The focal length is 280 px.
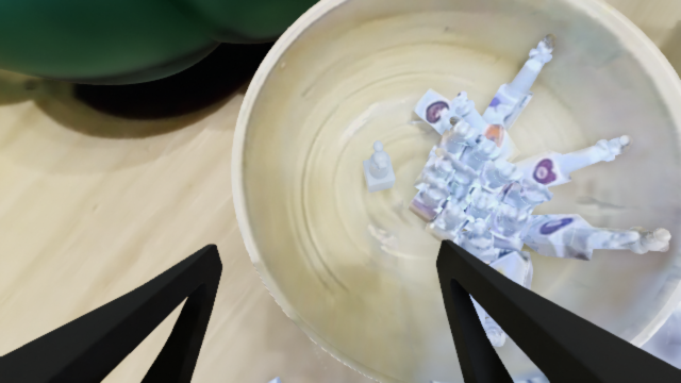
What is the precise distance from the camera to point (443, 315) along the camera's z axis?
0.710 ft

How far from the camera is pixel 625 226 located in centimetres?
19.0

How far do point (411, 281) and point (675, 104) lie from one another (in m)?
0.204

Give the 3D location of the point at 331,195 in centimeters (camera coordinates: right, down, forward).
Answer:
(-0.9, 0.4, 26.8)

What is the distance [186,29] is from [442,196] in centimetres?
21.8

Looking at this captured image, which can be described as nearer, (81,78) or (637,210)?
(637,210)

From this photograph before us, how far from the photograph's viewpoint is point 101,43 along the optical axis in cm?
18.5

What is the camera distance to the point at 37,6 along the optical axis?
0.500ft

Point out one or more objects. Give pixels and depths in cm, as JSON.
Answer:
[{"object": "pale blue knobbed block", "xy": [452, 221], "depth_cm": 20.5}]

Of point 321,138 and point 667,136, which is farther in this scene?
point 321,138

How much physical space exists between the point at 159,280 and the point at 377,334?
0.497 ft

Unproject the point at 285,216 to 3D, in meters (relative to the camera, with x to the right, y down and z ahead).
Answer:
(-0.044, 0.020, 0.228)

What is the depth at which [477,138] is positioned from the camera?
205mm

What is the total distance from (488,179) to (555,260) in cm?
7.7

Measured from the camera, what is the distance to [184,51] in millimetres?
226

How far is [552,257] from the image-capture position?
0.712 ft

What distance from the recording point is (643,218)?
18.1cm

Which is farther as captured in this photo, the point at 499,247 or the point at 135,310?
the point at 499,247
